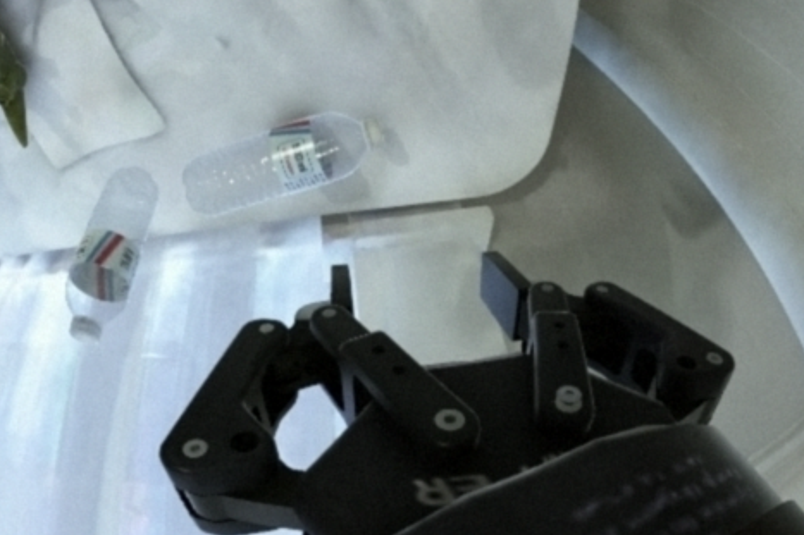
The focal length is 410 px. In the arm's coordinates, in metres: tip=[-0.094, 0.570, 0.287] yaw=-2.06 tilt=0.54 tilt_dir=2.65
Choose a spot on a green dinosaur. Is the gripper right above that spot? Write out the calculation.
Green dinosaur: at (0, 61)
Where the gripper would land: (360, 46)
Gap right in the picture ≈ -0.322 m
Gap up in the picture ≈ 0.066 m (measured in the arm's xy plane; from this camera angle, the point appears below the landing spot)
Picture right, in the arm's axes = (cos(yaw), sin(yaw)) = (cos(-2.06), sin(-2.06)) = (-0.470, -0.883)
Picture up, in the arm's axes = (-sin(yaw), cos(yaw)) = (0.883, -0.470)
Move = gap right · picture right + gap up · picture up = -0.322 · (-0.470, -0.883) + 0.066 · (0.883, -0.470) = (0.210, 0.253) m
Target = tip + move = (-0.094, 0.570) + (0.210, 0.253) = (0.116, 0.823) m
Distance to move = √(0.210² + 0.253²) = 0.329 m
Lined up (within 0.02 m)? 0.329 ≥ 0.02, so no
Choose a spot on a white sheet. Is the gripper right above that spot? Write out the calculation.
White sheet: at (102, 110)
Where the gripper would land: (360, 46)
Gap right in the picture ≈ -0.254 m
Gap up in the picture ≈ -0.027 m
Picture right, in the arm's axes = (cos(yaw), sin(yaw)) = (cos(-2.06), sin(-2.06)) = (-0.470, -0.883)
Picture up, in the arm's axes = (-sin(yaw), cos(yaw)) = (0.883, -0.470)
Move = gap right · picture right + gap up · picture up = -0.254 · (-0.470, -0.883) + (-0.027) · (0.883, -0.470) = (0.096, 0.237) m
Target = tip + move = (-0.094, 0.570) + (0.096, 0.237) = (0.002, 0.807) m
Distance to move = √(0.096² + 0.237²) = 0.256 m
Lined up (within 0.02 m)? 0.256 ≥ 0.02, so no
